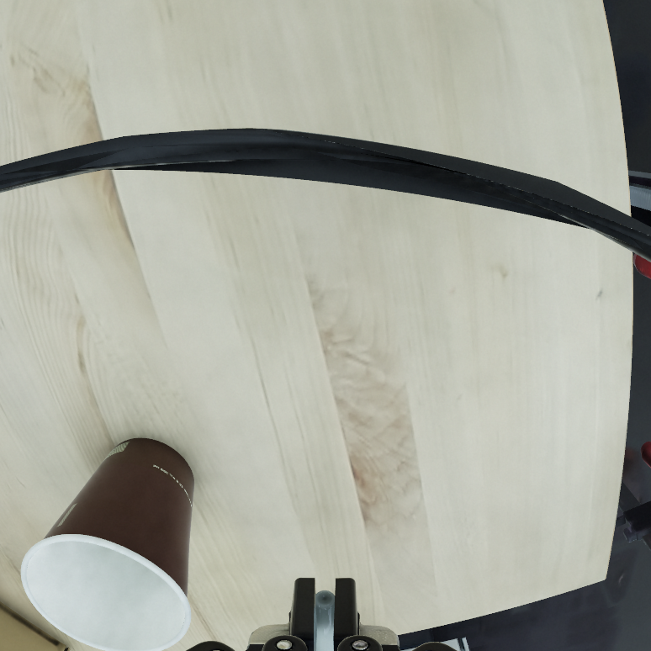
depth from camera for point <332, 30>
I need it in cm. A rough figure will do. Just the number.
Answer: 24
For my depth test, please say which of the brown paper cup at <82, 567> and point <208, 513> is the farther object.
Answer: point <208, 513>
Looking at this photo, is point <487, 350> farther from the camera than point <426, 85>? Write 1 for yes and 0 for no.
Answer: 1
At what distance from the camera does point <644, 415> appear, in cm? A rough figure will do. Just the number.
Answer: 134
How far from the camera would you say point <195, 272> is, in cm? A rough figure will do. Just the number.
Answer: 27
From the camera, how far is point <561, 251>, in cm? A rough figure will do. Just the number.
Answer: 28
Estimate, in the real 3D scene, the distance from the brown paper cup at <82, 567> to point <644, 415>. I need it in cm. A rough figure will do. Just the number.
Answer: 153
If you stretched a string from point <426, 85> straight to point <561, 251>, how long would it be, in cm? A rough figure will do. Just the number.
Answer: 12
